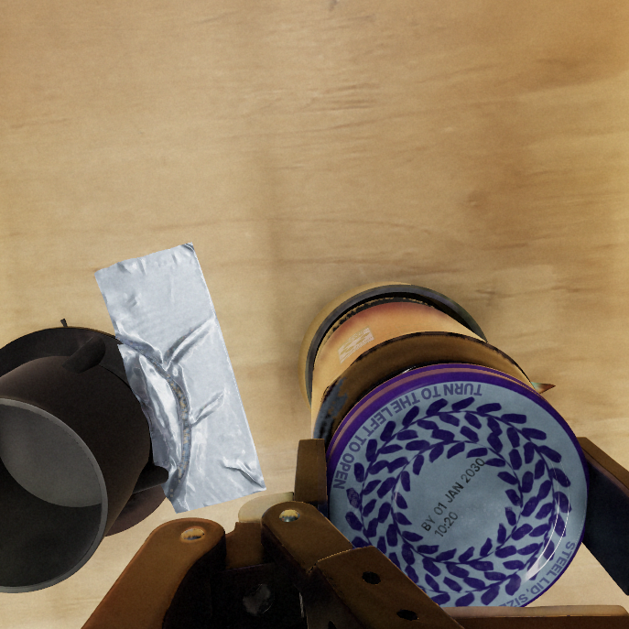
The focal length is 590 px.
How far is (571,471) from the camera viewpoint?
0.140m

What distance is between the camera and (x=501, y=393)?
0.452 ft

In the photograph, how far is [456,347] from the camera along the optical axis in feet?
0.535

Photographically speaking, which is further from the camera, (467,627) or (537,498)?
(537,498)

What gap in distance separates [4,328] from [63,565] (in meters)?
0.114

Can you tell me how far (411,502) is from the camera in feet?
0.471

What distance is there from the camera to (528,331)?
27.7 cm

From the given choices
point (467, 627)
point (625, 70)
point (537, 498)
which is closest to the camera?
point (467, 627)

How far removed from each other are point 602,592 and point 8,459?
0.985ft

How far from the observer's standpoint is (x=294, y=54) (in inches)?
10.26

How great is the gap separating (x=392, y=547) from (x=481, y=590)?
0.025 meters

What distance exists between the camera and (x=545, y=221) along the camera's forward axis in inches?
10.59

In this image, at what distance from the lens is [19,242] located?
0.902ft

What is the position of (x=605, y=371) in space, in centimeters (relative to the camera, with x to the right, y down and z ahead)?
(13.7, 2.7, 27.9)

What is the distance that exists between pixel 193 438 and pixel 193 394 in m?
0.022

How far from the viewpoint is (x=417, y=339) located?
0.169m

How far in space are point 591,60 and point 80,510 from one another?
312 mm

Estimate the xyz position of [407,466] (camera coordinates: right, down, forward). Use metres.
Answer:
(0.022, 0.036, 0.142)

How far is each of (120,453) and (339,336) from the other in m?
0.101

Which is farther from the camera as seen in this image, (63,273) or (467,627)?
(63,273)

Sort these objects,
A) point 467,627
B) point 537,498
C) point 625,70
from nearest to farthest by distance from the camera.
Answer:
point 467,627
point 537,498
point 625,70

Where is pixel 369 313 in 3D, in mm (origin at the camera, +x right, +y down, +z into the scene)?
(21, 0, 228)

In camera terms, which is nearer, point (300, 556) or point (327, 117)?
point (300, 556)
